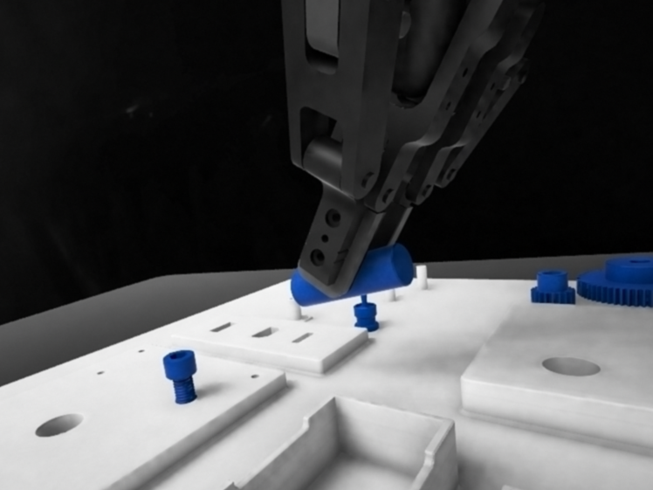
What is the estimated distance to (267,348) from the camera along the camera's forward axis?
0.22m

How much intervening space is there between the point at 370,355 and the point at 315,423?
3.79 inches

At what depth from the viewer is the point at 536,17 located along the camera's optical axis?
5.31 inches

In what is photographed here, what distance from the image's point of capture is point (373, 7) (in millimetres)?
84

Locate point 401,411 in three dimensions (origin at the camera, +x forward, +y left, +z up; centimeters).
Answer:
(12.1, -2.1, -4.9)

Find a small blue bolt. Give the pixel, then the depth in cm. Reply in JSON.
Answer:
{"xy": [182, 377], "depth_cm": 15.8}

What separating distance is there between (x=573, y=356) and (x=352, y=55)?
0.455 ft

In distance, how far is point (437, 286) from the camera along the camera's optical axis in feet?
1.14

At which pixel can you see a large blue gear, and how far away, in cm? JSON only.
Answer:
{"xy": [618, 279], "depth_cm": 27.2}

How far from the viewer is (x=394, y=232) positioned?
0.540 feet

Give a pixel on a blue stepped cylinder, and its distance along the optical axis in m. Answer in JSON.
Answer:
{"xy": [368, 315], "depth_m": 0.251}

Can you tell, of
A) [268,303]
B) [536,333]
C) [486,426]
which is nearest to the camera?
[486,426]

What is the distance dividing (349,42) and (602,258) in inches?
16.55

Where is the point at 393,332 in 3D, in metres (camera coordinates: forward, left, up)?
(0.249, -0.038, -0.052)

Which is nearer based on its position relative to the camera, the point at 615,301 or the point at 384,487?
the point at 384,487

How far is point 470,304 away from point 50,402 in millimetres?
252

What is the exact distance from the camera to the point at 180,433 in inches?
5.43

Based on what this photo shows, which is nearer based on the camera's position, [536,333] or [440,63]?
[440,63]

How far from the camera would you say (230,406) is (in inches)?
6.11

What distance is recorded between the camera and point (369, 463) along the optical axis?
12.8 cm
